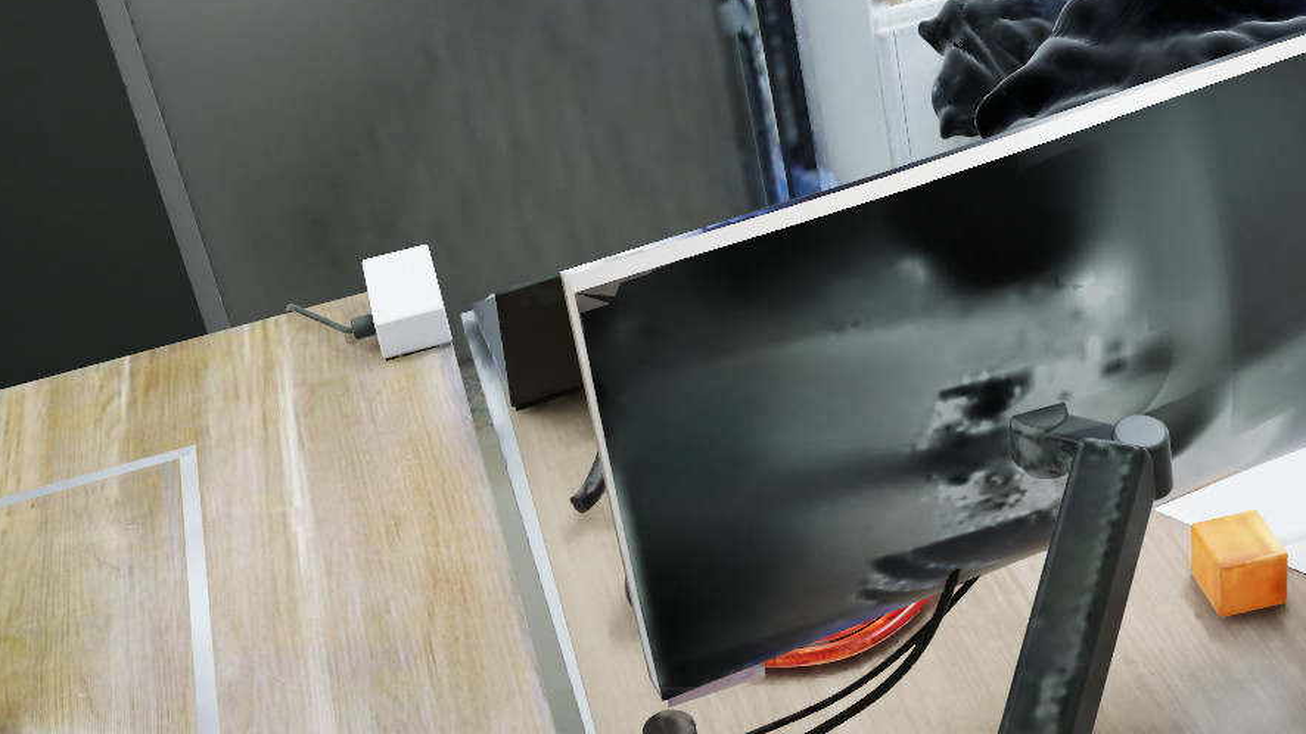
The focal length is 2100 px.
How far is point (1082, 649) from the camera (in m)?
1.255
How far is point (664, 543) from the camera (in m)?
1.391
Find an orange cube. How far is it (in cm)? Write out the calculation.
Position in the image: (1246, 560)
Endpoints: (1228, 515), (1250, 610)
Size in the image = √((1250 - 1228)² + (610 - 515)²) = 98 px
Real size ≈ 7.5 cm
Depth = focal length × real size / size in the image = 2100 × 7.5 / 98 = 160.7 cm
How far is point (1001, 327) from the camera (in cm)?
133.6
